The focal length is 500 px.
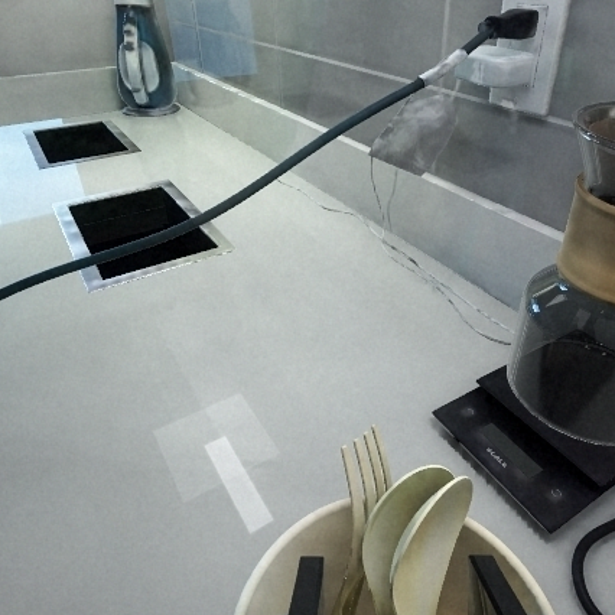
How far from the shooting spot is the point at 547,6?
0.39 m

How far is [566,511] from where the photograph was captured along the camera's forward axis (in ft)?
1.08

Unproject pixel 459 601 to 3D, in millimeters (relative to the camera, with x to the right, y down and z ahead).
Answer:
(53, 99, 174)

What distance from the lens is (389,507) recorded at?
152mm

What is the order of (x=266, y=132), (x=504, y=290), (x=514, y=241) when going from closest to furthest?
(x=514, y=241), (x=504, y=290), (x=266, y=132)

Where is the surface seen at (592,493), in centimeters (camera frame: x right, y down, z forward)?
(19.8, 12.7, 33.8)

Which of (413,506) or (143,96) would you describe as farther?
(143,96)

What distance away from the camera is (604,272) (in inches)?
11.82

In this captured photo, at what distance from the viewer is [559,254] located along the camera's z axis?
34.5 cm

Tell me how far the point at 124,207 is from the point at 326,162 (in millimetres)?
352

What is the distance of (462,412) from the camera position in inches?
15.85

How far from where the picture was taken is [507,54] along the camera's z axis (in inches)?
16.48

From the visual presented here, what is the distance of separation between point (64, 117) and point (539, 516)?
4.397 feet

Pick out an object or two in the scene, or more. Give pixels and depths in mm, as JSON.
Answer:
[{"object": "power cable", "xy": [113, 254], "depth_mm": 413}, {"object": "handheld vacuum", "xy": [140, 59], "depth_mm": 1168}, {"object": "glass coffee carafe", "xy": [579, 328], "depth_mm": 320}, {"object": "white charger", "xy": [518, 70], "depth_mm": 410}, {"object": "black scale", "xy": [553, 459], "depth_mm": 361}]

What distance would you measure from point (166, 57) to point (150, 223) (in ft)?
1.83

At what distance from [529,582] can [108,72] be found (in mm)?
1407

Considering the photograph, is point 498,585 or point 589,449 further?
point 589,449

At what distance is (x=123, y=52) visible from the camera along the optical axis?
3.833 feet
